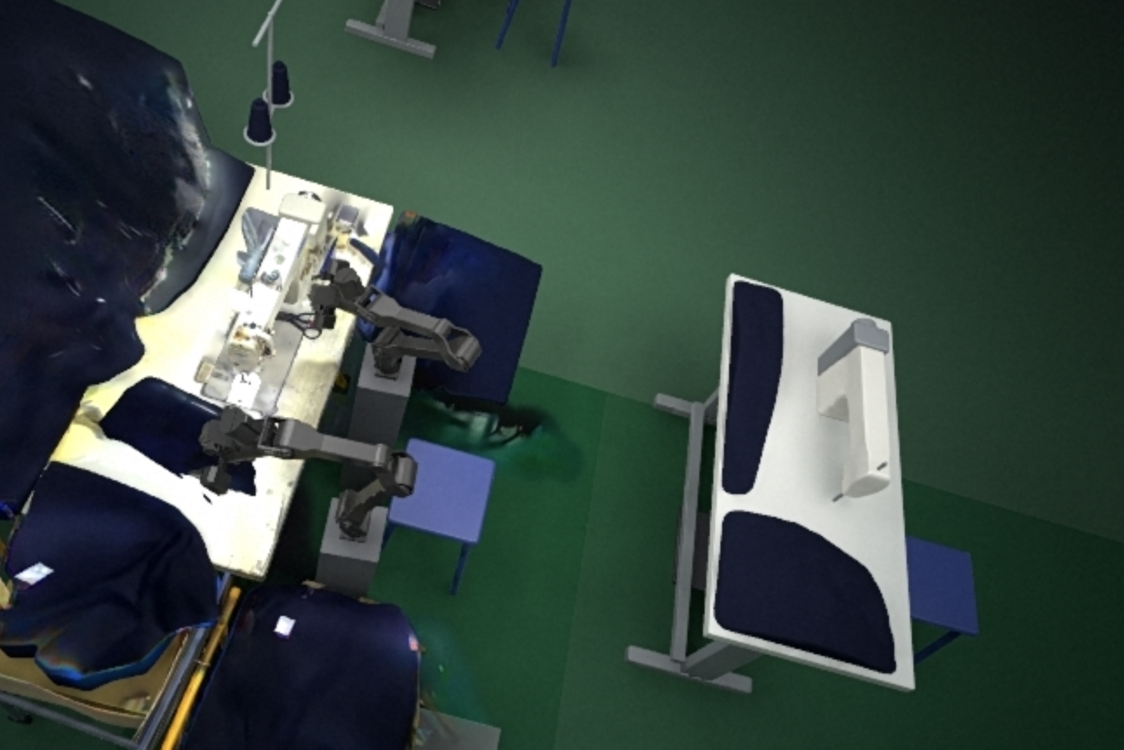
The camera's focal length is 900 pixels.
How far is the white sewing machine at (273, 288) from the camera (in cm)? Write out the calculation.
Physical size: about 53.8 cm
Edge pixels: (250, 391), (295, 193)
Size in pixels = sqrt((295 - 250)^2 + (391 - 193)^2) = 203 px
Depth = focal length * physical size / size in pixels = 900 * 53.8 / 203 = 238.5 cm
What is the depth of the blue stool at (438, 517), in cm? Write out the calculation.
Physical size: about 27.0 cm
Edge pixels: (389, 503), (481, 530)
Size in pixels = sqrt((481 - 389)^2 + (530 - 503)^2) = 96 px
Depth = focal length * physical size / size in pixels = 900 * 27.0 / 96 = 253.1 cm
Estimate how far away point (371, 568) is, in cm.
220.8
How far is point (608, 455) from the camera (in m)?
3.272
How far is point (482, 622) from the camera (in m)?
2.852
